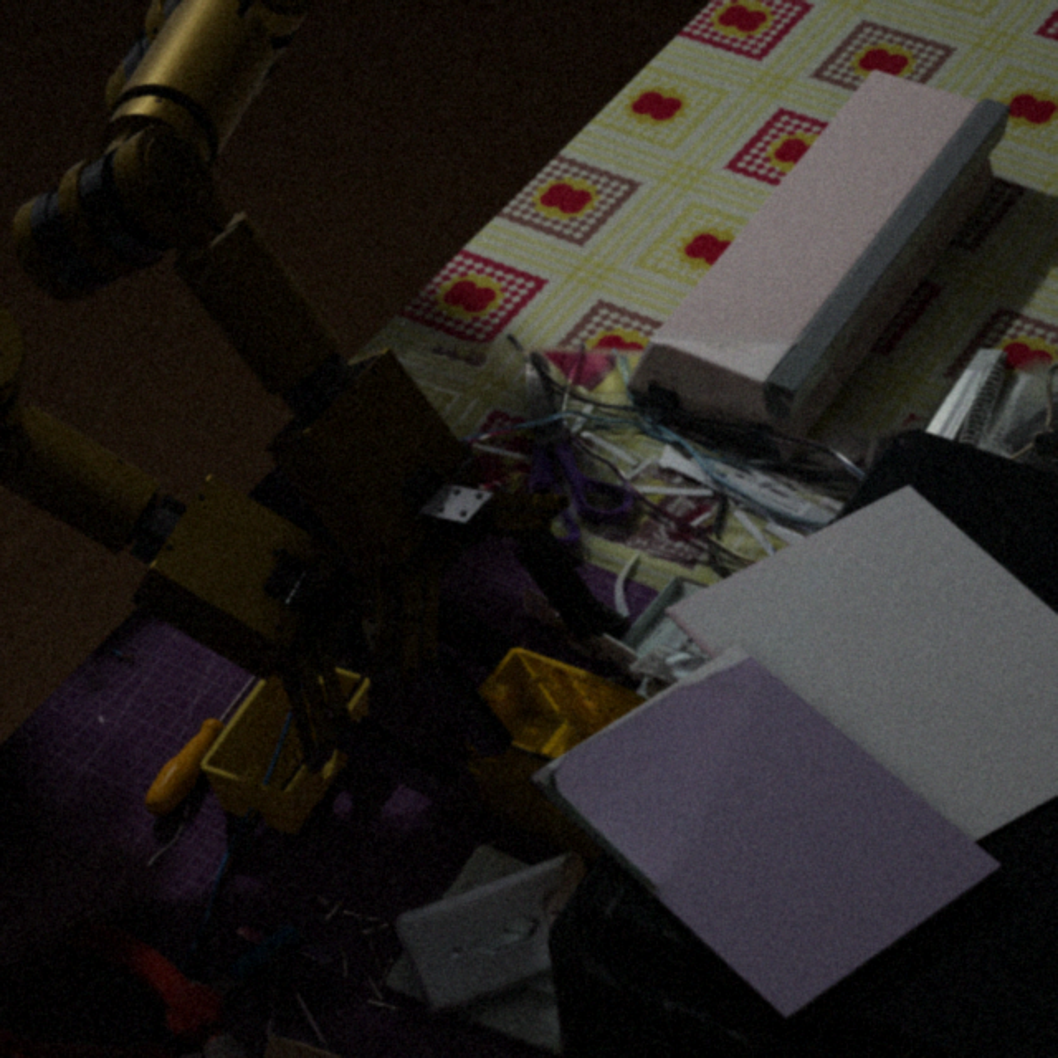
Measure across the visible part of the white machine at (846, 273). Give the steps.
Actual span ~ 12.0 cm
Edge pixels: (759, 208), (897, 311)
Span in pixels = sqrt((897 - 759)**2 + (311 - 208)**2) = 172 px
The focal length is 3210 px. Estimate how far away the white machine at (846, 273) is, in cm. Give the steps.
Distance = focal length * actual span / span in pixels = 3210 * 12.0 / 172 = 224.0 cm
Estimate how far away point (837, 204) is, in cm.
223.2
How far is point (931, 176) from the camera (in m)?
2.234
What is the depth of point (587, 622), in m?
1.879
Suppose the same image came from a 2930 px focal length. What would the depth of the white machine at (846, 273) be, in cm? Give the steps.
Distance = focal length * actual span / span in pixels = 2930 * 12.0 / 172 = 204.4 cm
